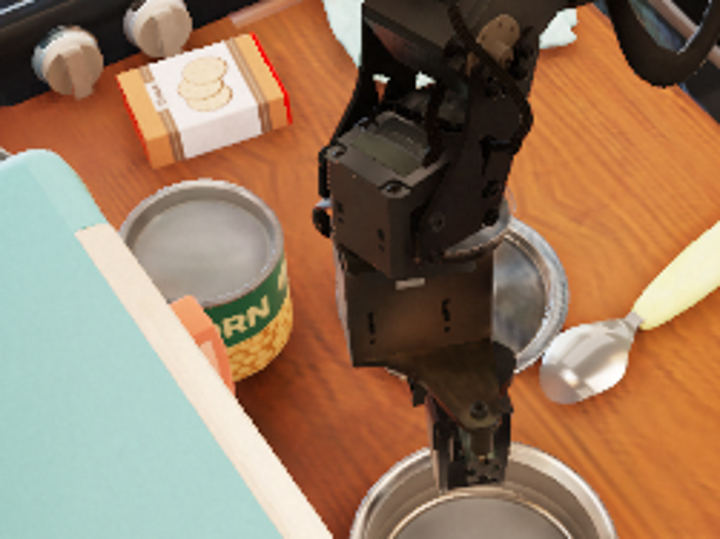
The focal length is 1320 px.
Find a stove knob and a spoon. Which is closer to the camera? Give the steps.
Stove knob: pixel (176, 27), depth ≈ 64.8 cm
Spoon: pixel (580, 368), depth ≈ 54.0 cm
Depths: 54.0 < 64.8
Answer: spoon
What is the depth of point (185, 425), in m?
0.367
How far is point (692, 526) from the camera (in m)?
0.512
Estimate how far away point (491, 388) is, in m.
0.417
